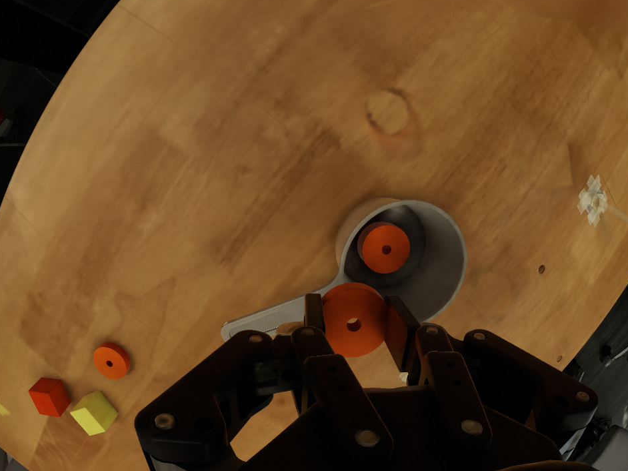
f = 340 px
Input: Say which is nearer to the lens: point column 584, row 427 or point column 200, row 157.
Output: Point column 584, row 427.
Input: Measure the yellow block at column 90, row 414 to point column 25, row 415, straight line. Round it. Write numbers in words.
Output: Sixteen centimetres.
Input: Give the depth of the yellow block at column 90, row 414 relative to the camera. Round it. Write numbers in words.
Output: Twenty-five centimetres.
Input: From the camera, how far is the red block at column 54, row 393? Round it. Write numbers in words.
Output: Twenty-five centimetres.
